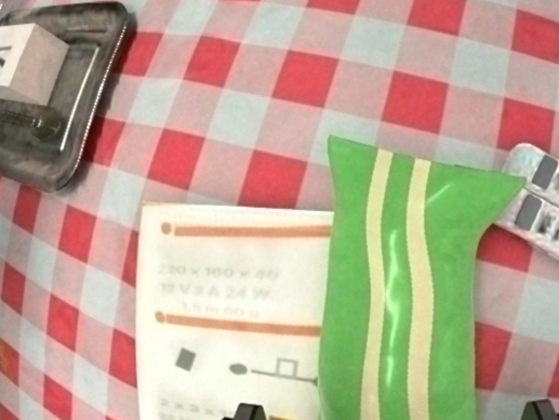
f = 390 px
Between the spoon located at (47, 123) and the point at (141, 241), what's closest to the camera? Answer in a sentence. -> The closer one is the point at (141, 241).
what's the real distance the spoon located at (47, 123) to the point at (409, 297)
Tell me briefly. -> Approximately 35.2 centimeters.
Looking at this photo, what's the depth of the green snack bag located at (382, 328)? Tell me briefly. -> Looks like 15.9 centimeters.
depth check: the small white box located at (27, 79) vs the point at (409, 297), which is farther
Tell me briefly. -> The small white box located at (27, 79), by depth.
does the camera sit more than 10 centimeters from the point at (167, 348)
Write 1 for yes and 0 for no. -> 1
